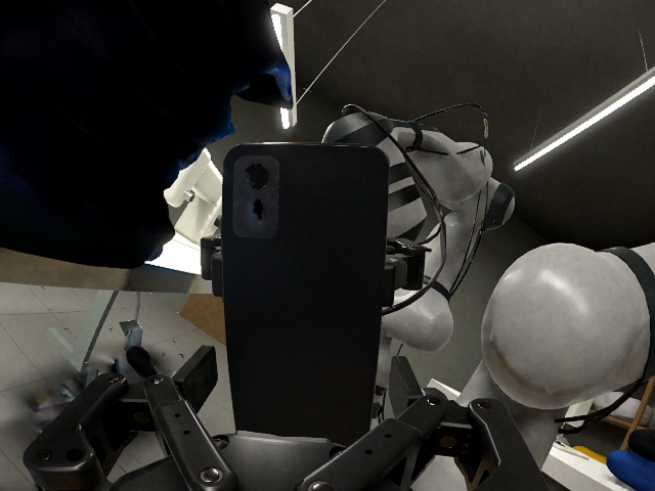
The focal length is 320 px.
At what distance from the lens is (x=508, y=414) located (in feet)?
0.28

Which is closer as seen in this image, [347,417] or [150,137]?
[347,417]

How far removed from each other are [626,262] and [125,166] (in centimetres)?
35.8

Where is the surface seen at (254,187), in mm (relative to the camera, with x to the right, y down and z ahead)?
(-33, -26, 139)

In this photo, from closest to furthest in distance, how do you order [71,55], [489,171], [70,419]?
[70,419] → [71,55] → [489,171]

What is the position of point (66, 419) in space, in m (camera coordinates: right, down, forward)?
(-0.082, 0.055, 0.066)

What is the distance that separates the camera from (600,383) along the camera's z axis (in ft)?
0.39

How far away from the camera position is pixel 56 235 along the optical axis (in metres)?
0.14

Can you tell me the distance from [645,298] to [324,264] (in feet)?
0.69

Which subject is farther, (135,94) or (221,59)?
(221,59)

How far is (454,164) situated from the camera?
1.621 ft

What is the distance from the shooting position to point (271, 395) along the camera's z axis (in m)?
0.15

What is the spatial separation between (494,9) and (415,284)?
192.8cm

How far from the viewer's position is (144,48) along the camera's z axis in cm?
14.7

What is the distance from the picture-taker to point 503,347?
15.4 cm

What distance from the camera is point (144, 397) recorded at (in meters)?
0.10

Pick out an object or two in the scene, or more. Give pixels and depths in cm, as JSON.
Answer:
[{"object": "black smartphone", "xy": [281, 217], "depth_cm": 14.1}, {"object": "black fabric", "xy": [29, 223], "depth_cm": 11.5}]

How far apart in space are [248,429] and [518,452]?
0.459ft
